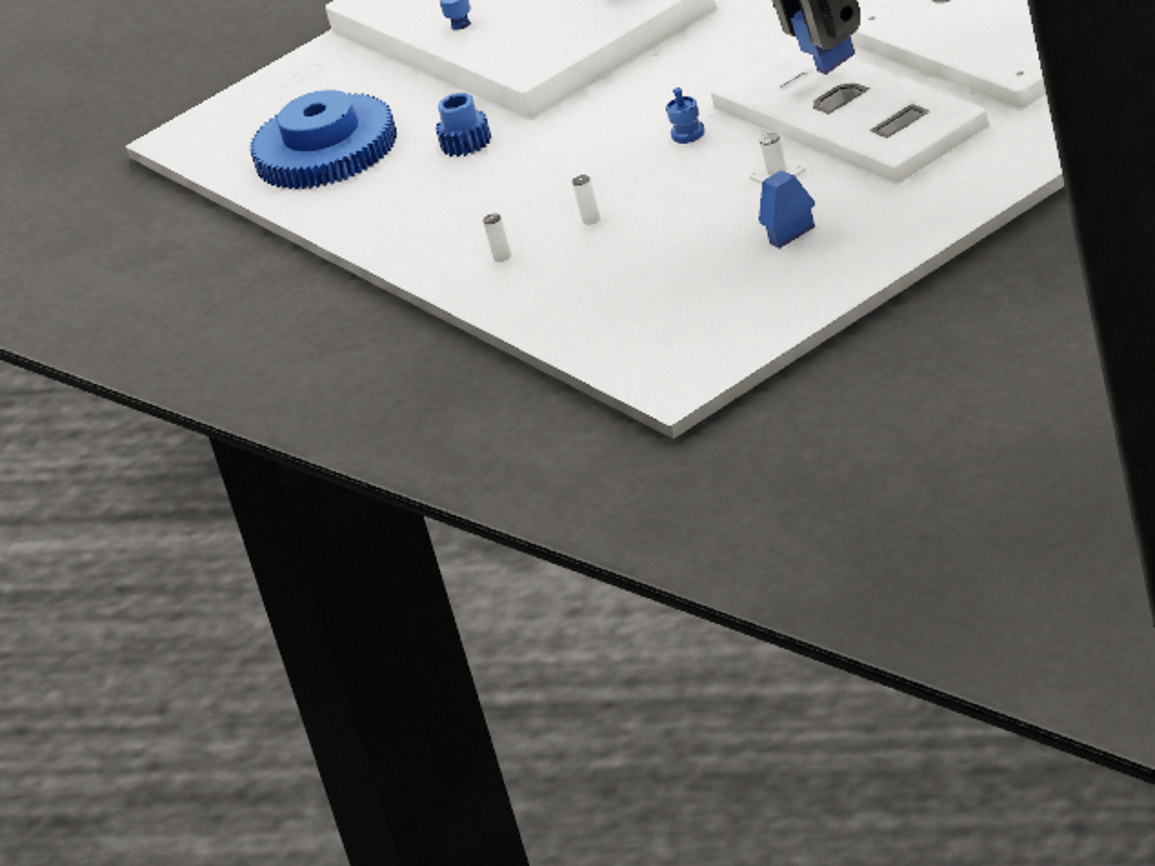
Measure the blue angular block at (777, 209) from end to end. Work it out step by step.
Physical size ≈ 2.2 cm
Opposite edges: (758, 222), (807, 192)
Size in pixels = √((807 − 758)² + (222 − 192)²) = 57 px
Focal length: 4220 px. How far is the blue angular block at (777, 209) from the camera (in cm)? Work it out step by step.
Depth = focal length × physical size ÷ size in pixels = 4220 × 2.2 ÷ 57 = 162.9 cm
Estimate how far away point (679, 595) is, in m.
1.470
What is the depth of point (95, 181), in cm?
184.0
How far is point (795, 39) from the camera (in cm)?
176.1
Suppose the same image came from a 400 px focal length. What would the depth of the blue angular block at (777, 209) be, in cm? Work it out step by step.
Depth = focal length × physical size ÷ size in pixels = 400 × 2.2 ÷ 57 = 15.4 cm
